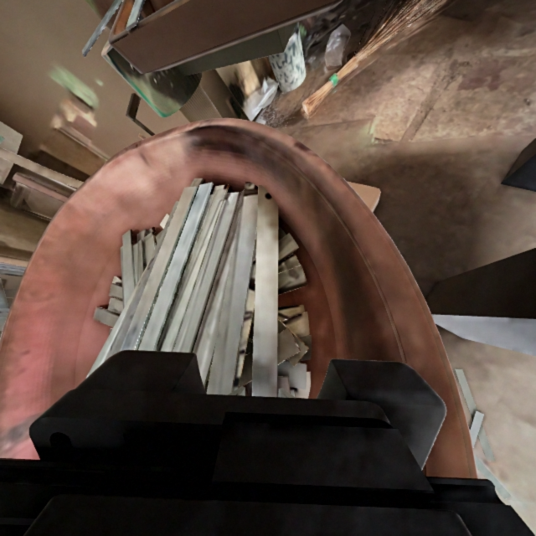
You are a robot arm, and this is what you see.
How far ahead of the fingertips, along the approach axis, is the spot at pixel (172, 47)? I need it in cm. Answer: 21 cm
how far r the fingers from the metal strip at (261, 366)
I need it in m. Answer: 0.02 m
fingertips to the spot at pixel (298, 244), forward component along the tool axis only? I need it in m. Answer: 0.08 m
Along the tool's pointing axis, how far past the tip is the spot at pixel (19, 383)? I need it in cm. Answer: 8 cm
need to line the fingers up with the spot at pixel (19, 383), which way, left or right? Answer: left
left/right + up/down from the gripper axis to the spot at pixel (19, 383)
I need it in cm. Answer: left 31 cm and down 8 cm
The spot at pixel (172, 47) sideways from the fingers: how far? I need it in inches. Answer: left 5 in
